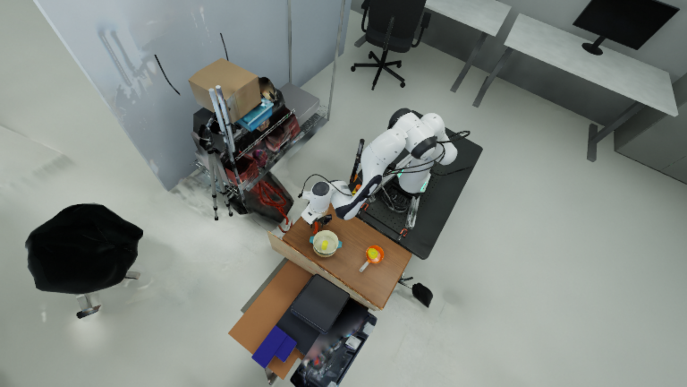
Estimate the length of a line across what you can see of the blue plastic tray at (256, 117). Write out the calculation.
Physical size ≈ 22.0 cm
Edge pixels: (244, 127), (272, 102)
Apparent size = √((272 - 244)² + (127 - 102)²) = 38 px
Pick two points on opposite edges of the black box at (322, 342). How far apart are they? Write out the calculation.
Physical size ≈ 36.8 cm
Edge pixels: (283, 313), (351, 364)
Apparent size = √((351 - 283)² + (364 - 313)²) = 85 px
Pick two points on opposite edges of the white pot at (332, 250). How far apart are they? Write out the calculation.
Physical size ≈ 13.3 cm
Edge pixels: (314, 250), (337, 236)
Apparent size = √((337 - 314)² + (250 - 236)²) = 27 px
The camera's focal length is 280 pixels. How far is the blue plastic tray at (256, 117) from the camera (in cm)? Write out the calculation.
Distance = focal length · physical size / apparent size = 280 · 22.0 / 38 = 162.1 cm
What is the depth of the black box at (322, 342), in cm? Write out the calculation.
Distance = focal length · physical size / apparent size = 280 · 36.8 / 85 = 121.2 cm
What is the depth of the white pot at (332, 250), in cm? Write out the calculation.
Distance = focal length · physical size / apparent size = 280 · 13.3 / 27 = 137.9 cm
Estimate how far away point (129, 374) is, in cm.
150.0
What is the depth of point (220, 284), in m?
1.80
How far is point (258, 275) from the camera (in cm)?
186.7
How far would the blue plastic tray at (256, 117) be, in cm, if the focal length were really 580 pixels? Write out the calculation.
Distance = focal length · physical size / apparent size = 580 · 22.0 / 38 = 335.8 cm
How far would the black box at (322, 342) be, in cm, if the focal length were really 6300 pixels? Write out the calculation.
Distance = focal length · physical size / apparent size = 6300 · 36.8 / 85 = 2727.5 cm
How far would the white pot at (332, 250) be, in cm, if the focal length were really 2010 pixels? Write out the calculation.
Distance = focal length · physical size / apparent size = 2010 · 13.3 / 27 = 990.1 cm
